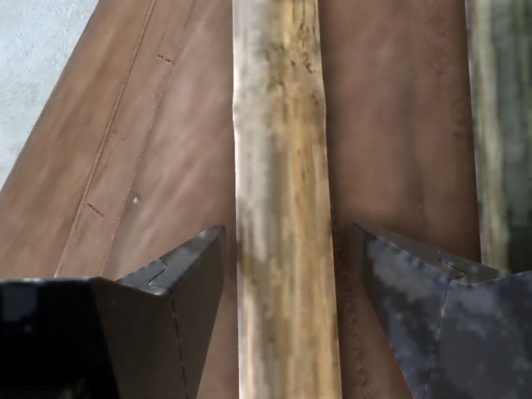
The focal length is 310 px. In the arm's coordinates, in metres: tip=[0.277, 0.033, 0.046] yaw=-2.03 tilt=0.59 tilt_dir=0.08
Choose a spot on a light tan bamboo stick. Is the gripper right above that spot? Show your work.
Light tan bamboo stick: pixel (268, 73)
Where the gripper would land: (296, 238)
Error right in the image ≈ 0.001 m
Error up in the image ≈ 0.053 m
Image right, in the arm's axes = (cos(yaw), sin(yaw)) = (cos(-2.03), sin(-2.03)) = (-0.443, -0.896)
Image up, in the arm's axes = (-sin(yaw), cos(yaw)) = (0.896, -0.443)
Move = error right × image right + error up × image up = 0.001 × (-0.443, -0.896) + 0.053 × (0.896, -0.443) = (0.047, -0.024) m
Target = tip + move = (0.277, 0.033) + (0.047, -0.024) = (0.324, 0.009) m
Distance to move = √(0.047² + (-0.024)²) = 0.053 m
Lined up (within 0.02 m)? 0.053 ≥ 0.02, so no
